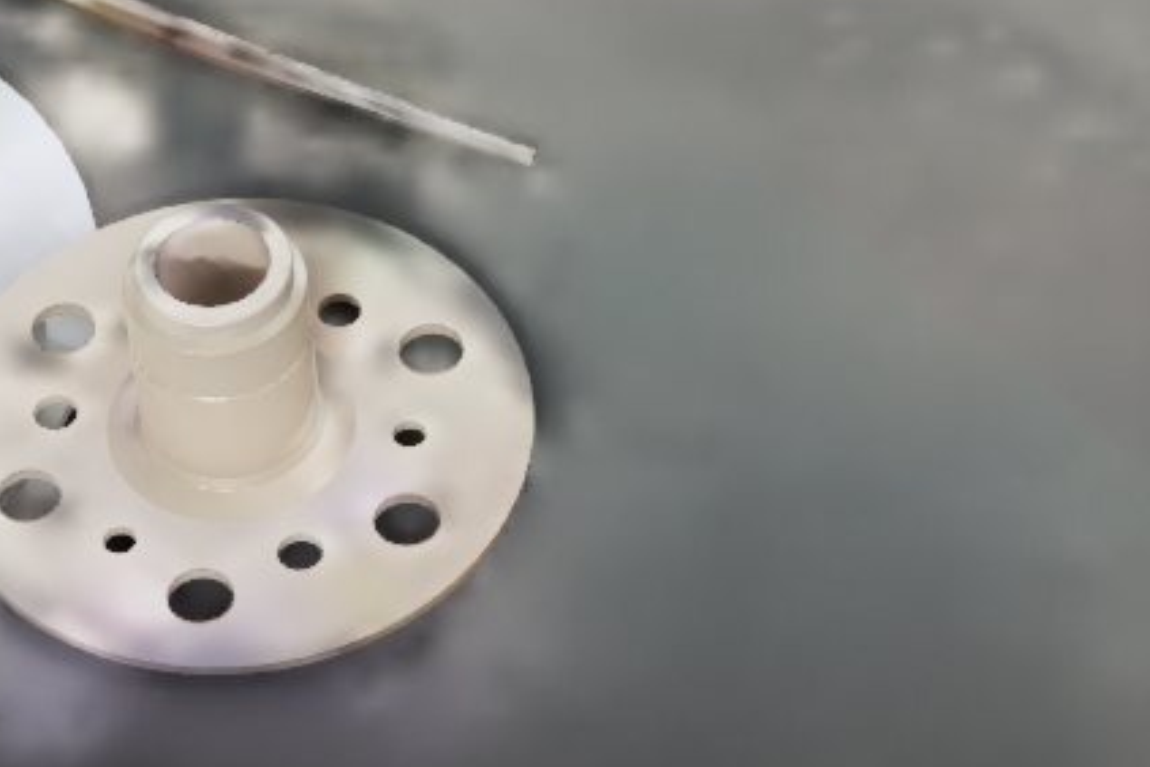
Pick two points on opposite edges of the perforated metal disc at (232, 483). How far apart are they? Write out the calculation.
Physical size: about 7.7 cm
Opposite edges: (232, 198), (232, 674)
Size in the image = 674 - 198 = 476 px
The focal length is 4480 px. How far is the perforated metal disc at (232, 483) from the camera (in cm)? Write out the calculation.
Depth = focal length * physical size / size in the image = 4480 * 7.7 / 476 = 72.5 cm
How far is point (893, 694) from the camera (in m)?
0.70
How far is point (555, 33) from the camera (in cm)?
80.4
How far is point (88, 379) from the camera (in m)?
0.76
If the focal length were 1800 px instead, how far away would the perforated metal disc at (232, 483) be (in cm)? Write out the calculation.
Depth = focal length * physical size / size in the image = 1800 * 7.7 / 476 = 29.1 cm
